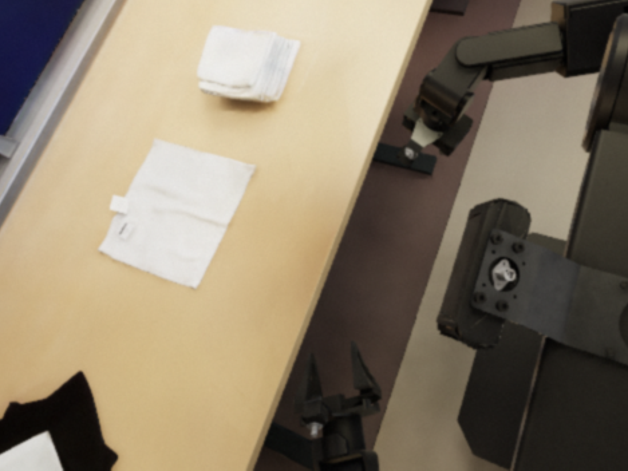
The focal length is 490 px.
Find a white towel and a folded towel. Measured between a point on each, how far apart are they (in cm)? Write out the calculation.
White towel: at (165, 224), depth: about 112.6 cm
Folded towel: at (243, 59), depth: about 114.3 cm
Offset across the image: about 41.9 cm
Depth offset = 114.3 - 112.6 = 1.7 cm
Distance = sqrt(offset across the image^2 + depth offset^2) = sqrt(41.9^2 + 1.7^2) = 41.9 cm
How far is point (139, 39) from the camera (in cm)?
135.9
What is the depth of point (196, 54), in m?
1.286
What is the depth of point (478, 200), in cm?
172.5
